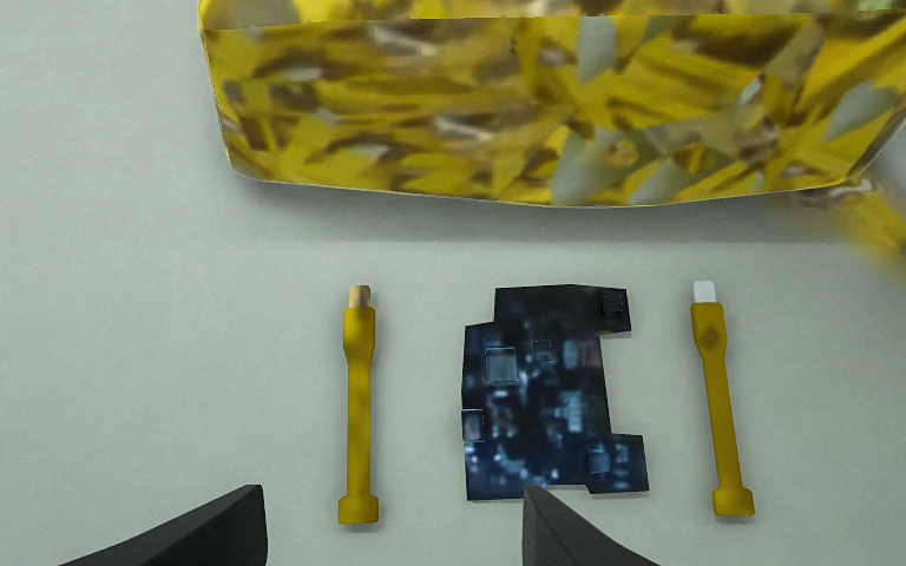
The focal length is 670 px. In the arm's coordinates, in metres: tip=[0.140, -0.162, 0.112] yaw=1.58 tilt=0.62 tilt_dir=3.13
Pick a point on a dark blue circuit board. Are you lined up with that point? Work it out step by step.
Dark blue circuit board: at (551, 410)
Where the gripper would land, going straight down: (411, 514)
Error right in the image: about 0.039 m
Error up in the image: about 0.028 m
Image right, in the arm's axes = (cos(yaw), sin(yaw)) = (cos(1.58), sin(1.58)) = (-0.009, 1.000)
Image up, in the arm's axes = (-sin(yaw), cos(yaw)) = (-1.000, -0.009)
Move = error right * image right + error up * image up = 0.039 * (-0.009, 1.000) + 0.028 * (-1.000, -0.009) = (-0.028, 0.039) m
New position = tip + move = (0.140, -0.162) + (-0.028, 0.039) = (0.112, -0.123) m
Distance to move = sqrt((-0.028)^2 + 0.039^2) = 0.048 m
Lined up (within 0.02 m)? 0.048 >= 0.02, so no
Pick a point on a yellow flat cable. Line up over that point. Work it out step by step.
Yellow flat cable: at (716, 386)
Where the gripper would land, going straight down: (411, 514)
Error right in the image: about 0.087 m
Error up in the image: about 0.034 m
Image right, in the arm's axes = (cos(yaw), sin(yaw)) = (cos(1.58), sin(1.58)) = (-0.009, 1.000)
Image up, in the arm's axes = (-sin(yaw), cos(yaw)) = (-1.000, -0.009)
Move = error right * image right + error up * image up = 0.087 * (-0.009, 1.000) + 0.034 * (-1.000, -0.009) = (-0.035, 0.087) m
New position = tip + move = (0.140, -0.162) + (-0.035, 0.087) = (0.105, -0.075) m
Distance to move = sqrt((-0.035)^2 + 0.087^2) = 0.094 m
Lined up already (within 0.02 m)? 0.094 >= 0.02, so no
